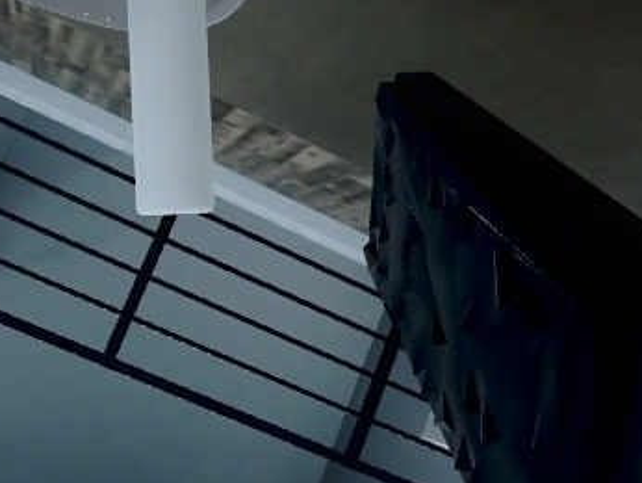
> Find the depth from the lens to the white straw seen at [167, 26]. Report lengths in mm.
116 mm.
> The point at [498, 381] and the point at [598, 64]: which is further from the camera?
The point at [598, 64].
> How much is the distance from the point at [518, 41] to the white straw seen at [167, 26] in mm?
215 mm.
